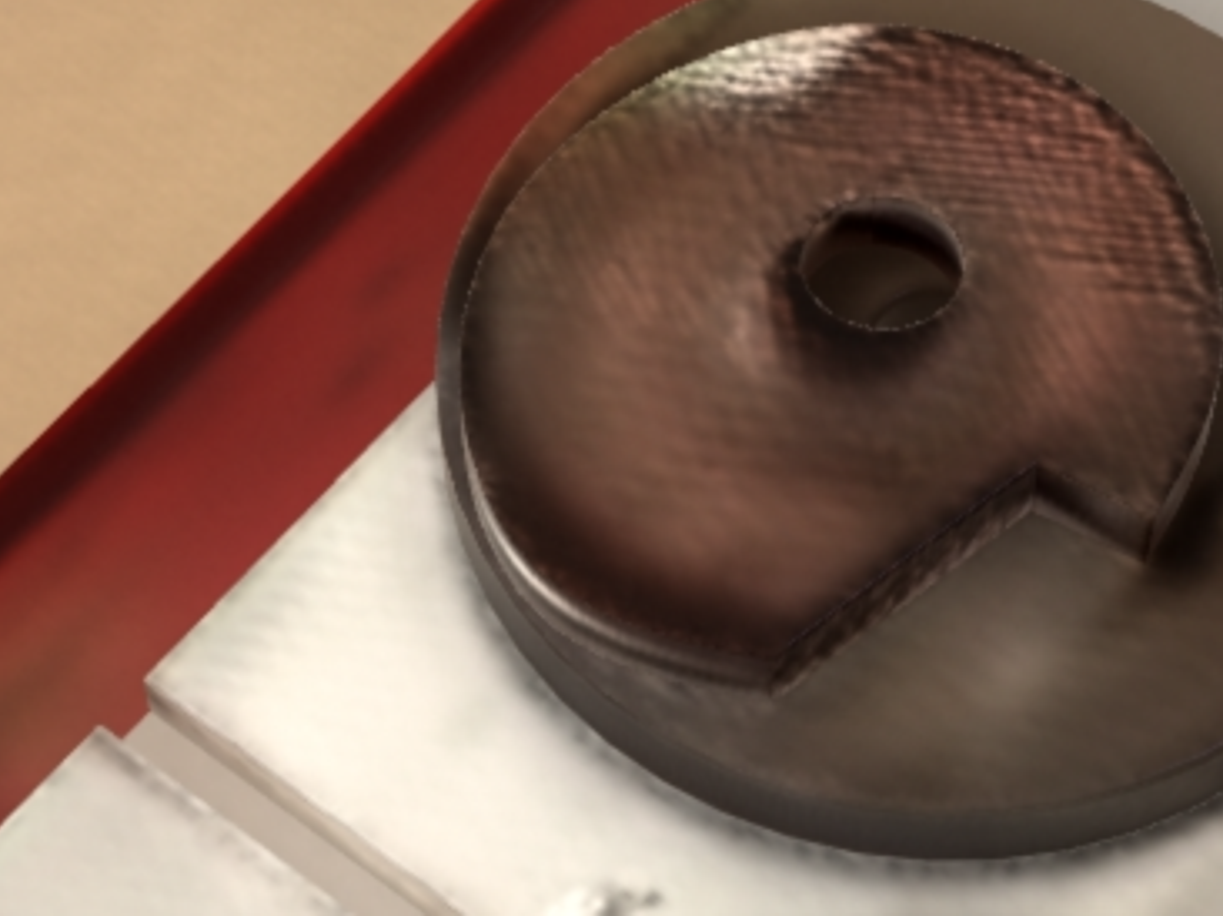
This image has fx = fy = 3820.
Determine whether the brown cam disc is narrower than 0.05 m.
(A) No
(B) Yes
A
